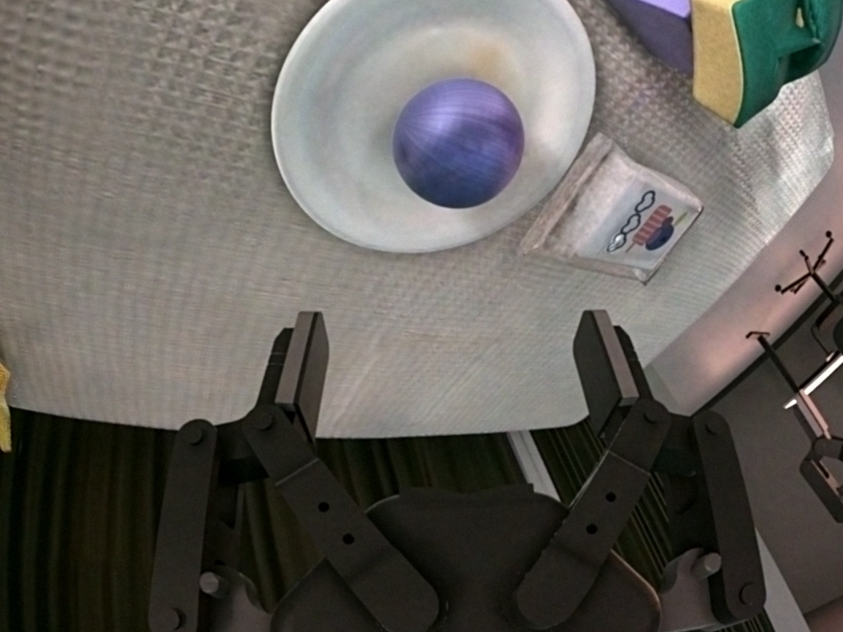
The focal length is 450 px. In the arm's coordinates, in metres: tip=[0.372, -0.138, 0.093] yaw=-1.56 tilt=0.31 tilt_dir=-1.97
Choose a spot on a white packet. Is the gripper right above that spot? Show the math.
White packet: pixel (626, 217)
Where the gripper would land: (379, 146)
Offset right in the image ≈ 0.160 m
Offset up in the image ≈ -0.064 m
Image right, in the arm's axes = (cos(yaw), sin(yaw)) = (cos(-1.56), sin(-1.56)) = (0.011, -1.000)
Image up, in the arm's axes = (-sin(yaw), cos(yaw)) = (1.000, 0.011)
Move = offset right · image right + offset up · image up = 0.160 · (0.011, -1.000) + (-0.064) · (1.000, 0.011) = (-0.062, -0.161) m
Goal = tip + move = (0.372, -0.138) + (-0.062, -0.161) = (0.310, -0.299) m
Distance to move = √((-0.062)² + (-0.161)²) = 0.173 m
Lined up (within 0.02 m)? 0.173 ≥ 0.02, so no
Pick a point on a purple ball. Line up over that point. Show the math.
Purple ball: pixel (440, 135)
Where the gripper would land: (379, 146)
Offset right in the image ≈ 0.016 m
Offset up in the image ≈ 0.030 m
Image right, in the arm's axes = (cos(yaw), sin(yaw)) = (cos(-1.56), sin(-1.56)) = (0.011, -1.000)
Image up, in the arm's axes = (-sin(yaw), cos(yaw)) = (1.000, 0.011)
Move = offset right · image right + offset up · image up = 0.016 · (0.011, -1.000) + 0.030 · (1.000, 0.011) = (0.030, -0.016) m
Goal = tip + move = (0.372, -0.138) + (0.030, -0.016) = (0.402, -0.154) m
Distance to move = √(0.030² + (-0.016)²) = 0.034 m
Lined up before the move (within 0.02 m)? 0.034 ≥ 0.02, so no
